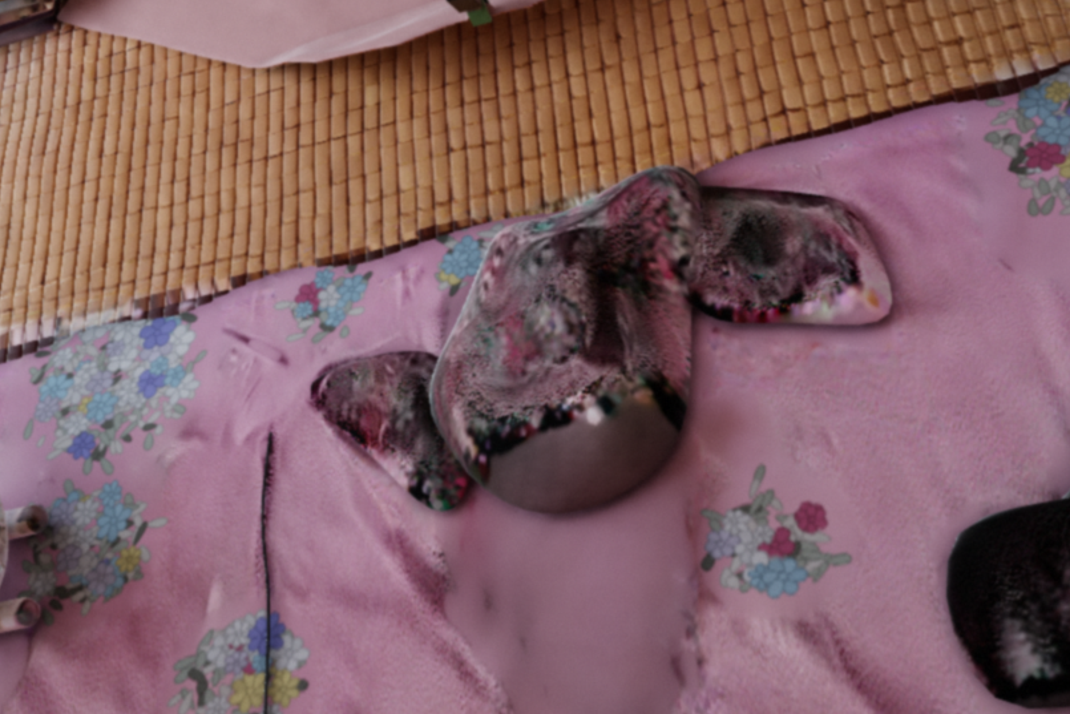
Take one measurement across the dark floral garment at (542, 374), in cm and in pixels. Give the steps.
Actual size ~ 52.2 cm
Edges: (392, 476), (810, 194)
Size in the image = sqrt((810 - 392)**2 + (476 - 194)**2) = 504 px
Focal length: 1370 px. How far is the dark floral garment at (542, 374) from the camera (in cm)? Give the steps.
Depth = focal length * actual size / size in the image = 1370 * 52.2 / 504 = 141.9 cm
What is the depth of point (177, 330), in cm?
162.1
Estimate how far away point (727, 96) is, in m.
1.532
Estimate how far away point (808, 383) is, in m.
1.340
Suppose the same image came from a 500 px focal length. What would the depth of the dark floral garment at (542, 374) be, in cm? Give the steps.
Depth = focal length * actual size / size in the image = 500 * 52.2 / 504 = 51.8 cm
